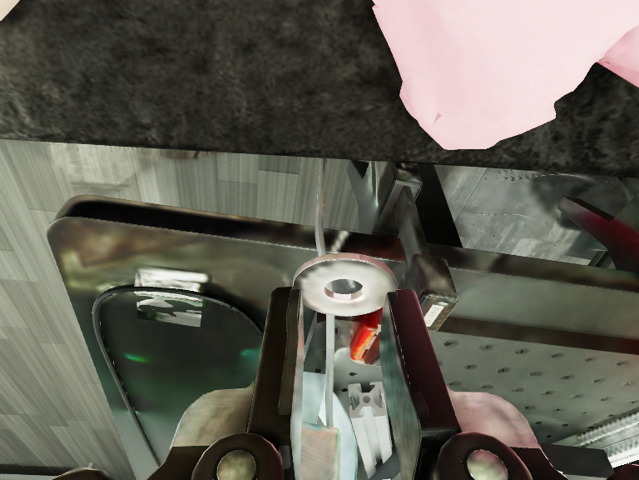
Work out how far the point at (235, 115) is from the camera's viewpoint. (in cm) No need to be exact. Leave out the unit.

20

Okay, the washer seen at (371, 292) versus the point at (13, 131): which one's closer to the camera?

washer seen at (371, 292)

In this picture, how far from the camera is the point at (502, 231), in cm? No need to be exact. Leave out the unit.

145

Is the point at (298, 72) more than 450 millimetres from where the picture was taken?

no

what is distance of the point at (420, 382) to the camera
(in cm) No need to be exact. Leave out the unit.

7

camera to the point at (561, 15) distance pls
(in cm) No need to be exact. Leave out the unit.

10

